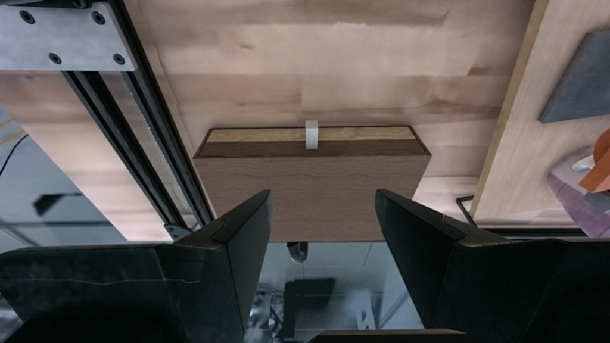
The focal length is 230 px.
Please compare the spot at (420, 114) and the spot at (132, 63) and say which is nearer to the camera. Reply in plain English. -> In this photo, of the spot at (420, 114) and the spot at (132, 63), the one closer to the camera is the spot at (132, 63).
depth of the spot at (447, 93)
Give it in centimetres. A rough figure will do. Reply in plain English. -> The distance between the lens and the spot at (447, 93) is 25 cm.
The spot at (243, 126) vs the spot at (225, 19), which is nearer the lens? Reply in plain English. -> From the camera's viewpoint, the closer of the spot at (243, 126) and the spot at (225, 19) is the spot at (225, 19).
how far is it the spot at (225, 19) to the spot at (303, 29)
Give it in centimetres. A rough figure will do. Reply in plain English. -> The spot at (303, 29) lies at a distance from the spot at (225, 19) of about 7 cm.
Is the spot at (303, 29) nearer than 40 cm to the camera or not? Reply YES or NO. -> YES.
Distance from camera to the spot at (61, 42): does it exceed 40 cm? Reply YES or NO. -> NO.
